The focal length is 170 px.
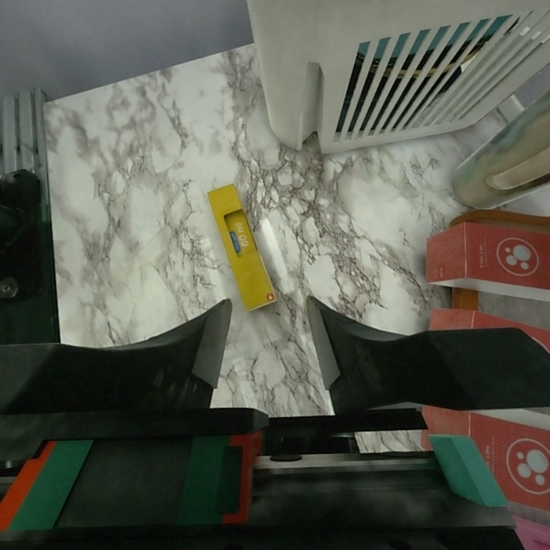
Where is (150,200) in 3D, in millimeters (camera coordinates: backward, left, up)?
(-258, 189, 114)

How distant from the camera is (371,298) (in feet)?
0.72

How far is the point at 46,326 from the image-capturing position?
227mm

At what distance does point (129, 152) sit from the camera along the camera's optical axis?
275 millimetres

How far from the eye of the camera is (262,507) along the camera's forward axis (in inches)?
0.94

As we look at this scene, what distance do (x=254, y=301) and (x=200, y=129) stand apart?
299 mm

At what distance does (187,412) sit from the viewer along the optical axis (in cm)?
2.6

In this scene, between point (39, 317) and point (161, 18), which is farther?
point (161, 18)

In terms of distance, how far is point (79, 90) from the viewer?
13.12 inches

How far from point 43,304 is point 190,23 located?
0.52m

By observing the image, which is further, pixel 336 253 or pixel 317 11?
pixel 336 253

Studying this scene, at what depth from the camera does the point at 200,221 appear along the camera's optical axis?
248mm

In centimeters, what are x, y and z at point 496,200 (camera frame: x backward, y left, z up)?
(-21.2, -27.8, 9.4)

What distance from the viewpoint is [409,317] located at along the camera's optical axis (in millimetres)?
214

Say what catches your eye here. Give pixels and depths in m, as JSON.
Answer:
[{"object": "white plastic basket", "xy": [329, 31], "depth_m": 0.134}, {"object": "red toothpaste box", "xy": [478, 264], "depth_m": 0.156}]

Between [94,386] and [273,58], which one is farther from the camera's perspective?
[273,58]

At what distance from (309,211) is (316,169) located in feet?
0.23

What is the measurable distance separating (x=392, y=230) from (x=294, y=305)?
0.17m
